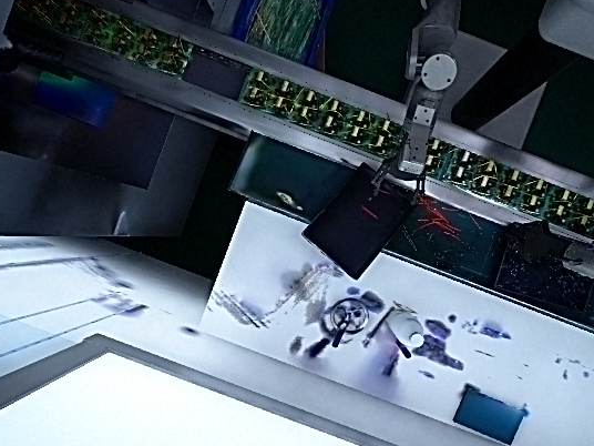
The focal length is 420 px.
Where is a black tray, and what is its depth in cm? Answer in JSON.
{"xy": [331, 229], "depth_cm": 100.2}
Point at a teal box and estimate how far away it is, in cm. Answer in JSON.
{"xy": [471, 412], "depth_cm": 112.2}
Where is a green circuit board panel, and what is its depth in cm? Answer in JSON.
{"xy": [549, 198], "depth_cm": 105.3}
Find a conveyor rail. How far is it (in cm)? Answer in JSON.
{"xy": [207, 104], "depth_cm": 103.4}
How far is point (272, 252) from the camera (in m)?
1.118
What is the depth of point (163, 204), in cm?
147.9
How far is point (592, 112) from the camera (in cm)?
182.6
